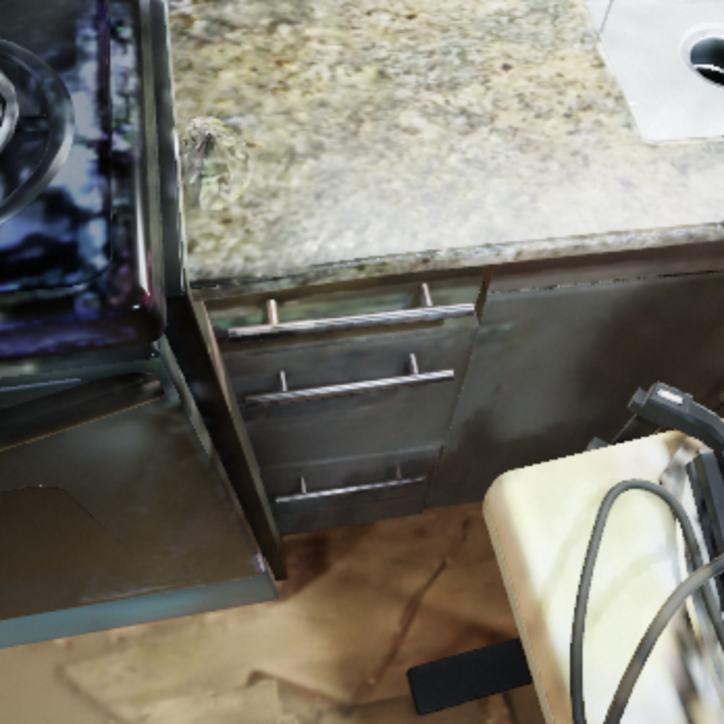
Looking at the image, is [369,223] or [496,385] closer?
[369,223]

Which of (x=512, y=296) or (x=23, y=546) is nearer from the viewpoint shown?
(x=512, y=296)

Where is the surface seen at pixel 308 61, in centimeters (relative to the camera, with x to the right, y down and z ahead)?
(-4.4, -25.5, 64.3)

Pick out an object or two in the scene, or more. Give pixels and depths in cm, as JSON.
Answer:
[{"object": "drawer", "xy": [373, 375], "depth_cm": 74.3}]

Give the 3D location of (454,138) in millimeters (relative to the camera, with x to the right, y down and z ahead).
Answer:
(77, -182, 603)

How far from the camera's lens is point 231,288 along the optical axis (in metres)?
0.535

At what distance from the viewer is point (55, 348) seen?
1.533ft

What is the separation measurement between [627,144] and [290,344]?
0.337 metres

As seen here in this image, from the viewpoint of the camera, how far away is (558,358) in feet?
2.596

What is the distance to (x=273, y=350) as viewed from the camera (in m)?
0.676

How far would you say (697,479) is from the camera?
0.484 metres

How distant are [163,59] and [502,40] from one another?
29.2 centimetres

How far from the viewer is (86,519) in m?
0.715

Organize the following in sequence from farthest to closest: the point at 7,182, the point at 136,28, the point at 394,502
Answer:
the point at 394,502
the point at 136,28
the point at 7,182

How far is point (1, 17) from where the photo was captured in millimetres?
574

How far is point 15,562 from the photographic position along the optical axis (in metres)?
0.790

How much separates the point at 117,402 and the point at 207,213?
0.517ft

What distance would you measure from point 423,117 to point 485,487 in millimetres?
686
